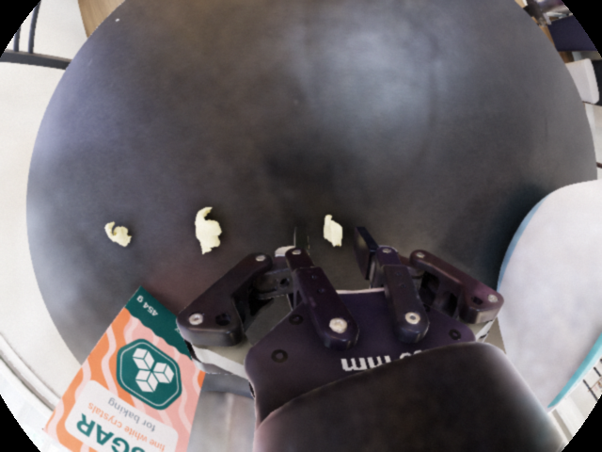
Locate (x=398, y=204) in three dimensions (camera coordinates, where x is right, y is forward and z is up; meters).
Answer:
(0.074, 0.169, 0.016)

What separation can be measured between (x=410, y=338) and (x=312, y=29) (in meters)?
0.179

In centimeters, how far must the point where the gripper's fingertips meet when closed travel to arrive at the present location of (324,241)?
1.0

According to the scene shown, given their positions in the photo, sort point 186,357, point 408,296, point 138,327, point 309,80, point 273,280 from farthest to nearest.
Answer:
1. point 186,357
2. point 138,327
3. point 309,80
4. point 273,280
5. point 408,296

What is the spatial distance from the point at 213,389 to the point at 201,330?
11.02 inches

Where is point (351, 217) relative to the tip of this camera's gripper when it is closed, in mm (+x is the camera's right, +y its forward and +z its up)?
(17, 3, 16)

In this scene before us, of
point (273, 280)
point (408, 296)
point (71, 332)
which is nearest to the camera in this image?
point (408, 296)

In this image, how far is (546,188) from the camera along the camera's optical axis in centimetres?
16.6

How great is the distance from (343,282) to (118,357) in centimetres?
19.4

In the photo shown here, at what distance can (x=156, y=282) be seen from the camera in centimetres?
18.8

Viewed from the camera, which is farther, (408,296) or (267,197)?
(267,197)

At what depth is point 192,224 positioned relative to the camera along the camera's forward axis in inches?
6.66

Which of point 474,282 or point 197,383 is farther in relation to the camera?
point 197,383

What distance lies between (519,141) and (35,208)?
529mm

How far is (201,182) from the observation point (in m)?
0.158

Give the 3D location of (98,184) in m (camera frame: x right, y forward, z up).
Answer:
(-0.177, 0.152, 0.036)

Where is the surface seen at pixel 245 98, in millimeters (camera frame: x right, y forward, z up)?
(-37, 138, 84)

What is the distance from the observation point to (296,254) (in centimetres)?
11.7

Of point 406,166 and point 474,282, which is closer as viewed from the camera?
point 474,282

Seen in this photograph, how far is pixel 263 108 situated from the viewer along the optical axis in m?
0.142

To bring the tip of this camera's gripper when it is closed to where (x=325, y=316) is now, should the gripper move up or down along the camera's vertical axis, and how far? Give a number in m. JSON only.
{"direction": "down", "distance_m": 0.019}

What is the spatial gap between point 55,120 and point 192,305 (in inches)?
9.49

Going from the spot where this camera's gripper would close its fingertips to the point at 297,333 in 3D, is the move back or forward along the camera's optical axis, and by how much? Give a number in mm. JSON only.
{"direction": "back", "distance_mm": 96}

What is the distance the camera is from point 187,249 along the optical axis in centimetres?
17.7

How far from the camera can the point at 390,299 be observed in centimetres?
8.0

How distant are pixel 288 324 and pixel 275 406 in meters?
0.032

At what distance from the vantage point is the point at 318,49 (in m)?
0.127
